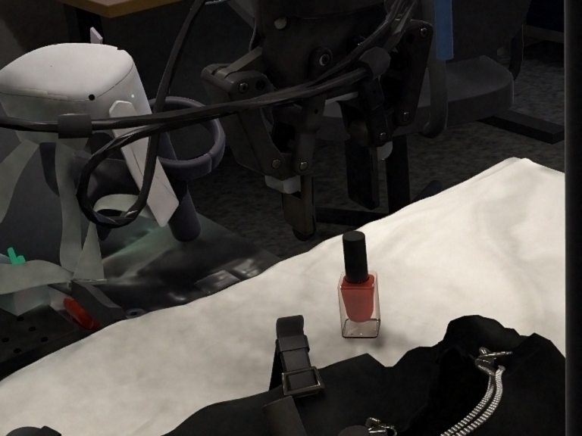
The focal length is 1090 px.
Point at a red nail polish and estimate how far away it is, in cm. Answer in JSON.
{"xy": [355, 298], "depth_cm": 80.3}
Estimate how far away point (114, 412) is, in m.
0.76
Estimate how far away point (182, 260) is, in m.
1.14
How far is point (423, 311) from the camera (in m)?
0.85
